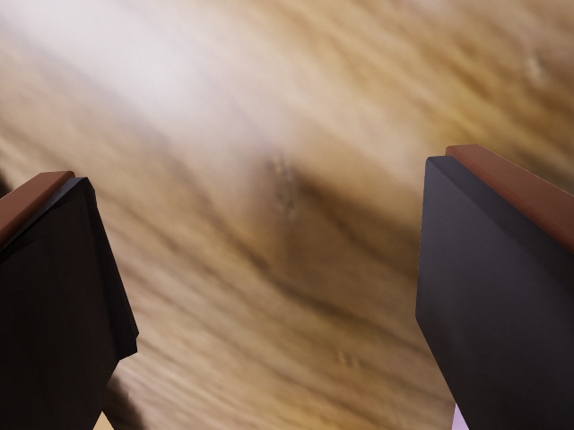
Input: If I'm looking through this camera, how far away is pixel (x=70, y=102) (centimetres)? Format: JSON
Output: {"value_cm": 9.9}
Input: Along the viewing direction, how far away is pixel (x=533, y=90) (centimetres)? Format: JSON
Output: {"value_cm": 9.3}
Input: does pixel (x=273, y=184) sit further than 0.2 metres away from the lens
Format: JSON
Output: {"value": false}
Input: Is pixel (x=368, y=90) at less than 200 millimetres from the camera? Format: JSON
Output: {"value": true}
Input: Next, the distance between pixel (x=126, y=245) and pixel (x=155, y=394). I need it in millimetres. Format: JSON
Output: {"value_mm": 40}
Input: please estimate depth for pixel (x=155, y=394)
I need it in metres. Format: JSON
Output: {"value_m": 0.119}
